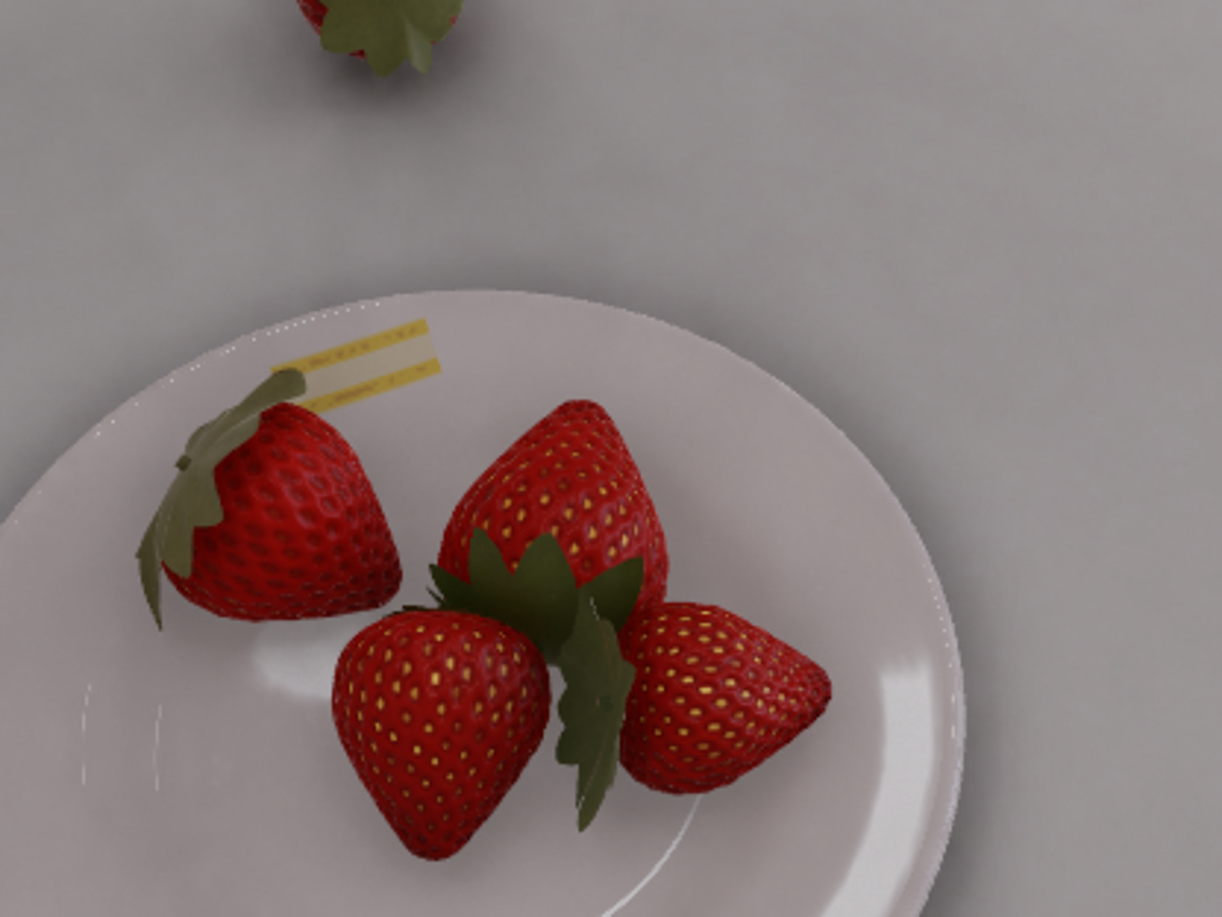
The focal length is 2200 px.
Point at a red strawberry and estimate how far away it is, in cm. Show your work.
Location: (309, 509)
Endpoints: (138, 560), (367, 475)
Size in the image = √((367 - 138)² + (560 - 475)²) = 244 px
True size ≈ 3.9 cm
Depth = focal length × true size / size in the image = 2200 × 3.9 / 244 = 35.2 cm
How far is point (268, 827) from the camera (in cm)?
33.3
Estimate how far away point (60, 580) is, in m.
0.35
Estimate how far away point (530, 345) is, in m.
0.37
